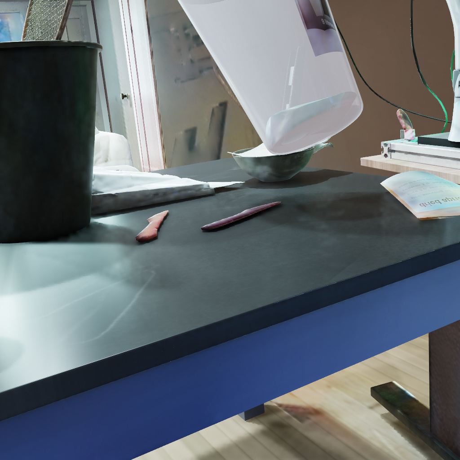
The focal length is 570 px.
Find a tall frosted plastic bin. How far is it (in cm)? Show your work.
Position in the image: (268, 72)
Endpoints: (228, 83), (334, 20)
Span in pixels = √((334 - 228)² + (83 - 20)²) = 123 px
True span ≈ 18.6 cm
Distance from the camera = focal length × true span / span in pixels = 570 × 18.6 / 123 = 86.2 cm
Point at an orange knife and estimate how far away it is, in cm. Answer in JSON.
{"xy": [157, 220], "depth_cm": 86.9}
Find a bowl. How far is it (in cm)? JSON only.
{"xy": [266, 173], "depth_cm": 109.9}
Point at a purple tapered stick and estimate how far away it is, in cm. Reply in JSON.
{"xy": [243, 215], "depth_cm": 84.1}
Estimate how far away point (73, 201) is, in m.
0.858
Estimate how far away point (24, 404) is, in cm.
41.8
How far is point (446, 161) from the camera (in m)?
1.154
